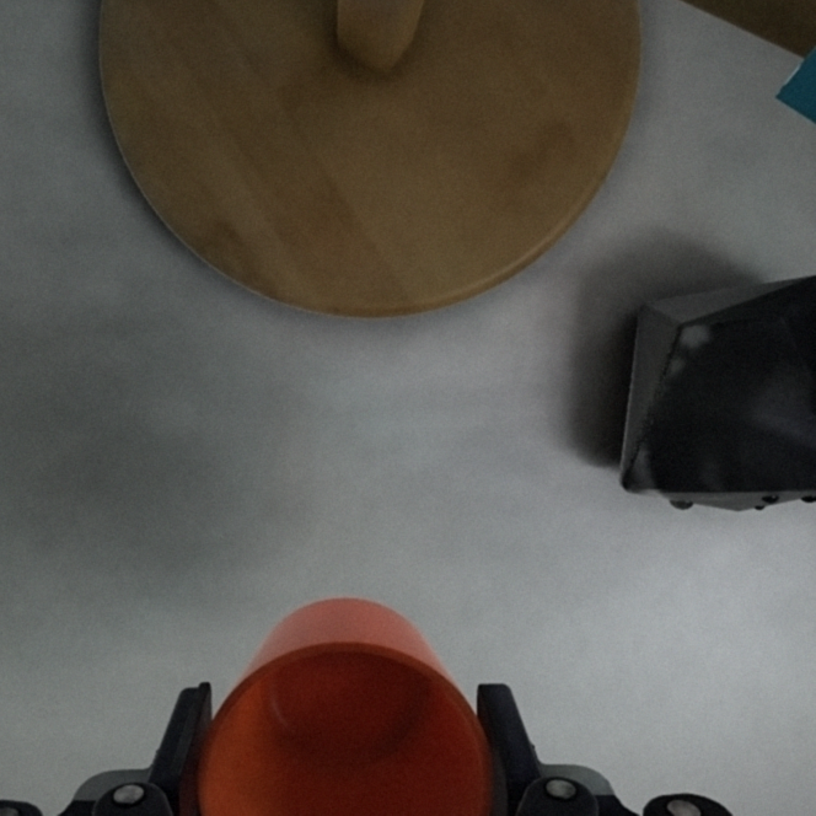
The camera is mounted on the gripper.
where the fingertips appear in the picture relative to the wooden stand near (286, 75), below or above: Below
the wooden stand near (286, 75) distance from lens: 0.25 meters
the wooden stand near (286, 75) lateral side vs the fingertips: Left
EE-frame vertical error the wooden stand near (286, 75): Up: 0.16 meters
